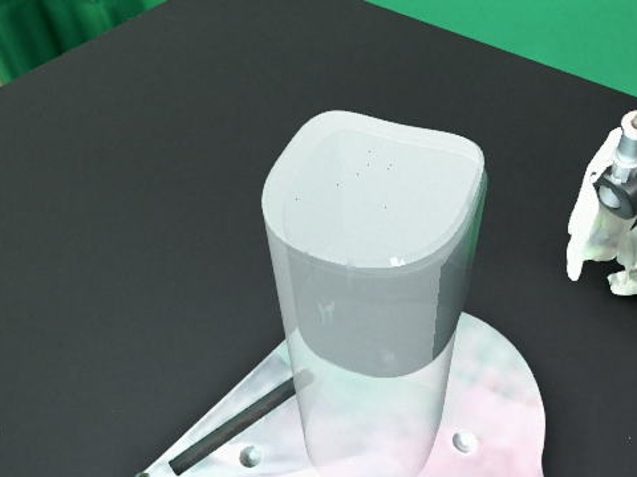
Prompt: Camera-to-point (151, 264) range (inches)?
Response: 19.7 in.

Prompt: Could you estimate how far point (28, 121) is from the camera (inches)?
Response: 25.0 in.

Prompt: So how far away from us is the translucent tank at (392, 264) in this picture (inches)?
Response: 8.0 in.

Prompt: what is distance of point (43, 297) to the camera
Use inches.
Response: 19.1 in.

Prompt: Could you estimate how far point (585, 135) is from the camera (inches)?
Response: 22.5 in.

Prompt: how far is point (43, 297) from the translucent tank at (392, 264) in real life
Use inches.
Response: 14.3 in.

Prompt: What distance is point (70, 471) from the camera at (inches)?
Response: 15.4 in.

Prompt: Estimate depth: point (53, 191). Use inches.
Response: 22.2 in.

